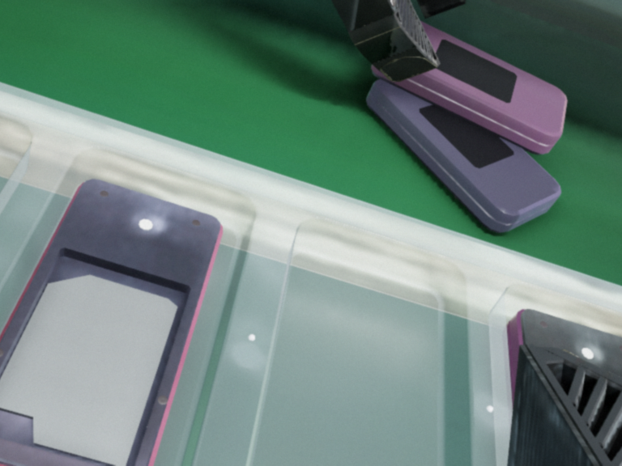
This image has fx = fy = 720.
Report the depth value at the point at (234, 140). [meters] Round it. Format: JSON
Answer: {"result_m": 0.36}
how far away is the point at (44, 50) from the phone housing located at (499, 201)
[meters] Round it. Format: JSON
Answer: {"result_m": 0.24}
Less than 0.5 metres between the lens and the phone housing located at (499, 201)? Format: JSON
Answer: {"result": true}
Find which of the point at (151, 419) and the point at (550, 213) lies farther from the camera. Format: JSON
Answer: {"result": "point at (550, 213)"}
